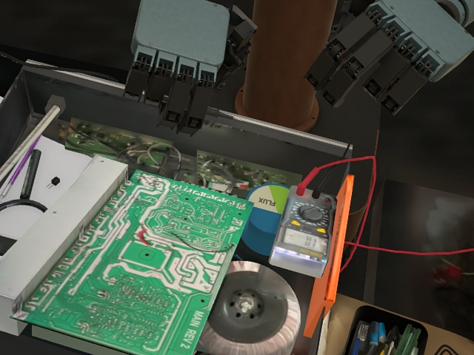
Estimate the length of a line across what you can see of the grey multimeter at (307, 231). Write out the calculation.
Real size: about 6.3 cm
Edges: (279, 224), (331, 238)
Size in pixels = sqrt((331 - 279)^2 + (238 - 224)^2) = 54 px
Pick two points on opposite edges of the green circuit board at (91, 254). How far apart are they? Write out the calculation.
Real size: about 20.3 cm
Edges: (22, 235), (218, 291)
Size in pixels = sqrt((218 - 22)^2 + (291 - 235)^2) = 204 px
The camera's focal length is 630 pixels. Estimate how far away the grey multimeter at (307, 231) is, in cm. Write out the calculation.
Distance from the camera = focal length * real size / size in pixels = 630 * 6.3 / 54 = 73.5 cm
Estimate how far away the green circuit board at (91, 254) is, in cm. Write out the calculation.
Distance from the camera = focal length * real size / size in pixels = 630 * 20.3 / 204 = 62.7 cm
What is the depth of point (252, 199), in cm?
80.0
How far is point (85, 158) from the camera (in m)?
0.864
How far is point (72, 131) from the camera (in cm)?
88.3
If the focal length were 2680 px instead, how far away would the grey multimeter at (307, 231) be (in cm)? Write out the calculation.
Distance from the camera = focal length * real size / size in pixels = 2680 * 6.3 / 54 = 312.7 cm
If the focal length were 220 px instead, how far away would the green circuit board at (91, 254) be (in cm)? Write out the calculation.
Distance from the camera = focal length * real size / size in pixels = 220 * 20.3 / 204 = 21.9 cm
